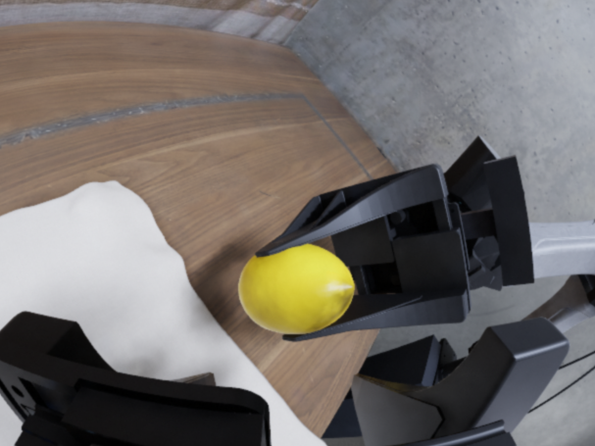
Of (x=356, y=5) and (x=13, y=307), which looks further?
(x=356, y=5)

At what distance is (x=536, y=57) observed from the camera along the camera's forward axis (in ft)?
1.930

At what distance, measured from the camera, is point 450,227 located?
18.6cm

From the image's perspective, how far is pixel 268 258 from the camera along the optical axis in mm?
178

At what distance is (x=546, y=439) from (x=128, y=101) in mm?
1962

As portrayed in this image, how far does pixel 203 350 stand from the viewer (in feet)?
0.859

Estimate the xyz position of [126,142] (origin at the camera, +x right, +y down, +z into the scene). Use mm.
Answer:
(-208, -100, 325)

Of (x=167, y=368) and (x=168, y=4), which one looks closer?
(x=167, y=368)

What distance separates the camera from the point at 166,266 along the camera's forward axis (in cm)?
27.0

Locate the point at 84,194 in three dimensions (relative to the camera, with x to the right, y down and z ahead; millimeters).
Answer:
(-200, -28, 239)

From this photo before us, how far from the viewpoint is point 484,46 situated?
658 mm

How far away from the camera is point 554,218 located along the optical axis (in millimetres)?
704

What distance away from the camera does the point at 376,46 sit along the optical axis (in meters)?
0.814

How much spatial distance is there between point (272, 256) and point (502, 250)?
0.161 metres

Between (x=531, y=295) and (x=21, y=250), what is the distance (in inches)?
48.00

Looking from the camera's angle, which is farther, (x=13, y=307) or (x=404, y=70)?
(x=404, y=70)

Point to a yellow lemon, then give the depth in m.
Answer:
(283, 285), 0.162 m

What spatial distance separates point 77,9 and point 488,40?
98.5 cm
